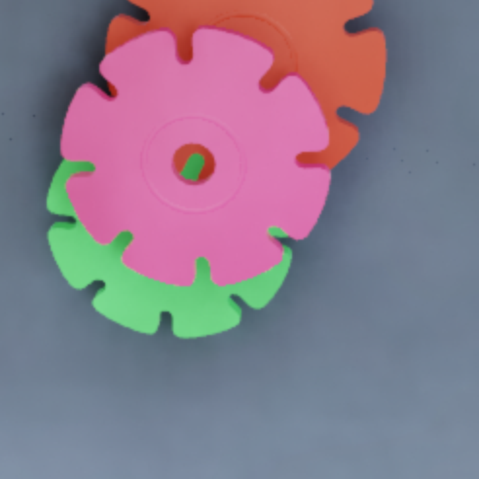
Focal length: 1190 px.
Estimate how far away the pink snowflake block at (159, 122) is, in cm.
14.8
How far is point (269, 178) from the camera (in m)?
0.145
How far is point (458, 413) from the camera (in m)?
0.168
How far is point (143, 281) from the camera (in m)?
0.163
